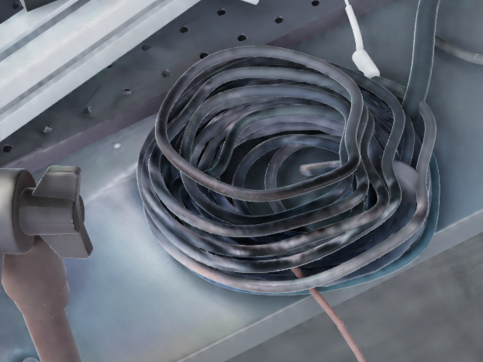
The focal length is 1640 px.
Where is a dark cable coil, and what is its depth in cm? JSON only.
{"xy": [319, 99], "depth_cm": 90.8}
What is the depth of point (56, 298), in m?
0.683
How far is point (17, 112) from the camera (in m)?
0.926
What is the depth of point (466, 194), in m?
0.898
